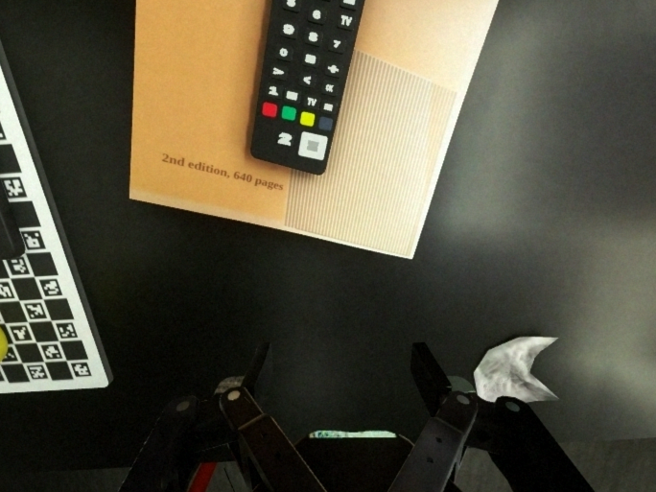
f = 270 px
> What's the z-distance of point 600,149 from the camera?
Around 19.9 centimetres.
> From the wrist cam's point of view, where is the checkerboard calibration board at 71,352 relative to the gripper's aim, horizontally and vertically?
Left: 23.5 centimetres, down: 4.3 centimetres.
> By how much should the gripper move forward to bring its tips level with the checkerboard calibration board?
Around 5.0 centimetres.
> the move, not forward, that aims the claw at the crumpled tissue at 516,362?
Right: 16.1 centimetres, down: 5.4 centimetres.
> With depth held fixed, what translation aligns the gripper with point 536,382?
Right: 17.6 centimetres, down: 6.9 centimetres.
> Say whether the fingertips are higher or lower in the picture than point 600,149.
Lower.
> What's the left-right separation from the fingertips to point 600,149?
Right: 19.5 centimetres.
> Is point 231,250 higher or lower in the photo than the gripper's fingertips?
Higher.
